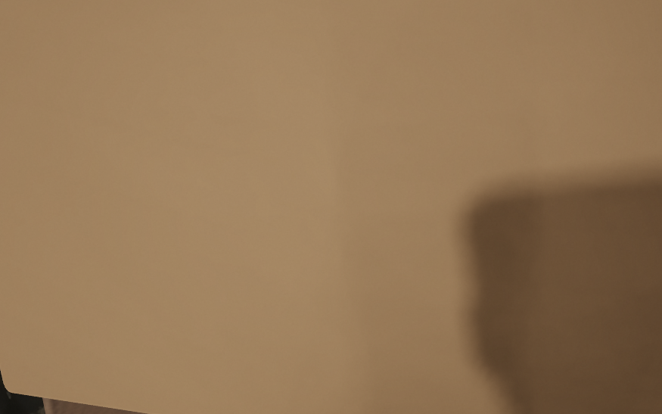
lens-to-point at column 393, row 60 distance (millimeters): 100
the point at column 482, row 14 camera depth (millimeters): 92
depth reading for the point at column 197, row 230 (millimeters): 127
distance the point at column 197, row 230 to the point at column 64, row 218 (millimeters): 50
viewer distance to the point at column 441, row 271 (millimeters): 105
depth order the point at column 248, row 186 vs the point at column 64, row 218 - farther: point at column 64, row 218
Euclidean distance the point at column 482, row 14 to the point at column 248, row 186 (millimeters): 70
